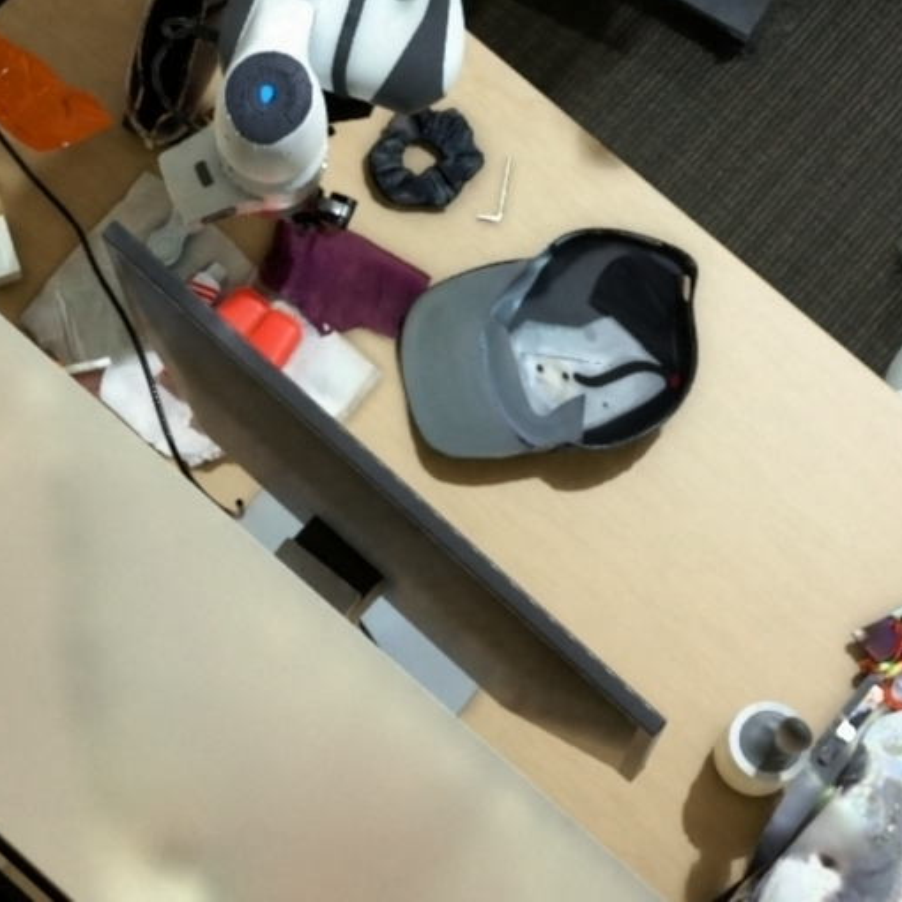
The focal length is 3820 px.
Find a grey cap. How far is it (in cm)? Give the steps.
Position in the image: (602, 374)
Edge pixels: (399, 351), (696, 334)
Size in the image = √((696 - 399)² + (351 - 334)²) = 297 px
Actual size ≈ 25.2 cm
Depth = focal length · actual size / size in the image = 3820 · 25.2 / 297 = 324.1 cm
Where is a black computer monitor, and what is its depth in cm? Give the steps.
Position in the image: (455, 614)
Edge pixels: (152, 349), (630, 783)
Size in the image = √((630 - 152)² + (783 - 349)²) = 646 px
Actual size ≈ 50.4 cm
Depth = focal length · actual size / size in the image = 3820 · 50.4 / 646 = 298.0 cm
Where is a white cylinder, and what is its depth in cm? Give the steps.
Position in the image: (764, 729)
Edge pixels: (734, 716), (790, 780)
Size in the image = √((790 - 734)² + (780 - 716)²) = 85 px
Actual size ≈ 6.7 cm
Depth = focal length · actual size / size in the image = 3820 · 6.7 / 85 = 301.1 cm
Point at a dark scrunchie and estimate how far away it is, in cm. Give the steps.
Position in the image: (467, 163)
Edge pixels: (368, 157), (484, 157)
Size in the image = 484 - 368 = 116 px
Actual size ≈ 10.0 cm
Depth = focal length · actual size / size in the image = 3820 · 10.0 / 116 = 329.3 cm
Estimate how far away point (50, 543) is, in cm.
244.1
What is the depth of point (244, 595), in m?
2.433
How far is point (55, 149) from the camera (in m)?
3.299
